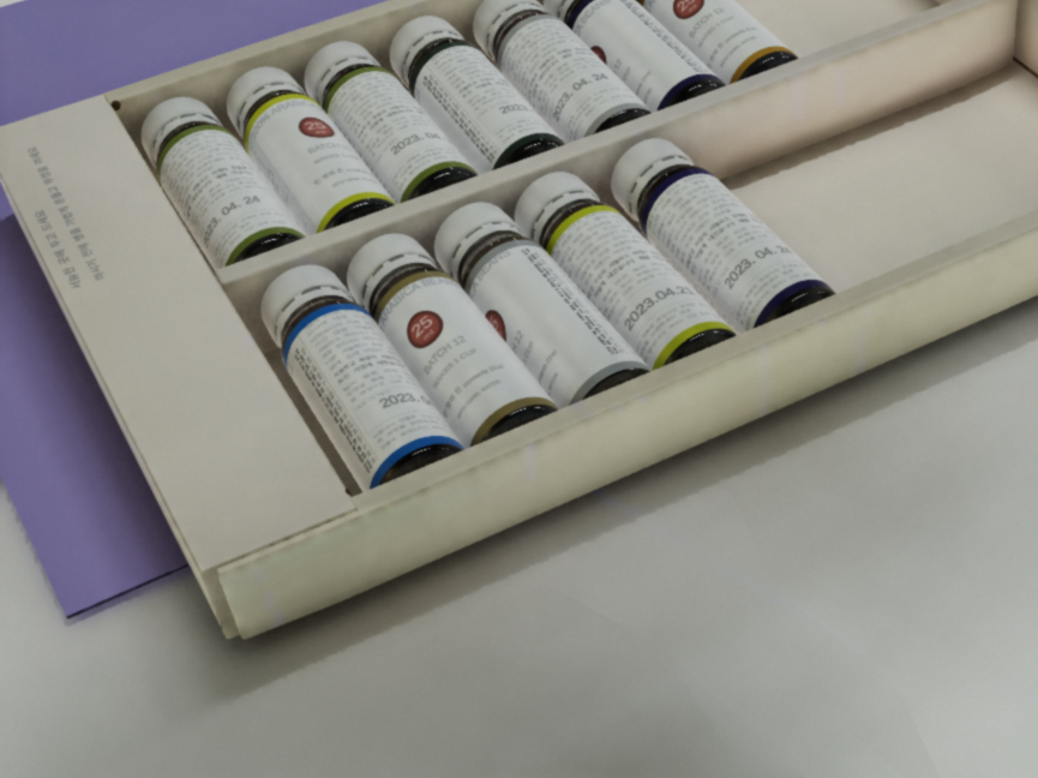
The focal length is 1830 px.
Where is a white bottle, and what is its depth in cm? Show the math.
Location: (210, 186)
Edges: (183, 220), (260, 171)
Size in the image = √((260 - 183)² + (220 - 171)²) = 91 px
True size ≈ 2.4 cm
Distance from the camera = focal length × true size / size in the image = 1830 × 2.4 / 91 = 48.3 cm
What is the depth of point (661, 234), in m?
0.47
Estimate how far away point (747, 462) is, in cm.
43.0
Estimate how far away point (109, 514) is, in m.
0.42
